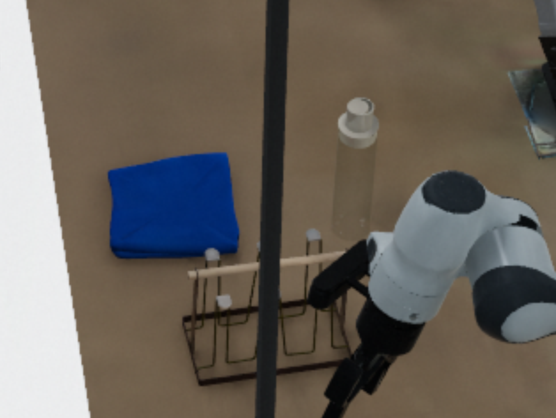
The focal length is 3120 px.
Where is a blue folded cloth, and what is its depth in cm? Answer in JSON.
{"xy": [170, 218], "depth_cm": 466.0}
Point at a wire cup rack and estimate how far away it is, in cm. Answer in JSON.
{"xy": [193, 319], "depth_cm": 445.3}
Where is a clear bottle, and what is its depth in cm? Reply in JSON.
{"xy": [358, 211], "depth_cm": 463.5}
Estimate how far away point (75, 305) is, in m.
4.57
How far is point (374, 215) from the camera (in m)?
4.72
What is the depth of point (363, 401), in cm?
447.2
